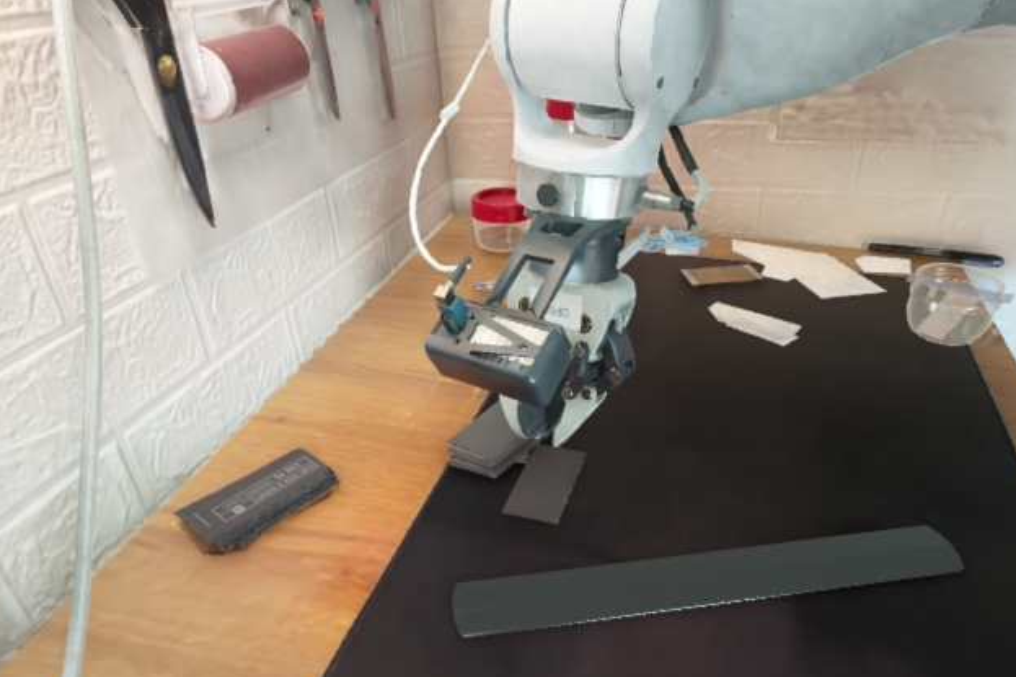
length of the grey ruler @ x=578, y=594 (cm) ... 30.9
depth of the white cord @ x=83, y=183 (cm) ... 24.7
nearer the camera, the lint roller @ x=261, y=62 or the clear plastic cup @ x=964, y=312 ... lint roller
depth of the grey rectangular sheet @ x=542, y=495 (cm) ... 49.4
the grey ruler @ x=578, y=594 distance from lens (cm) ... 42.0
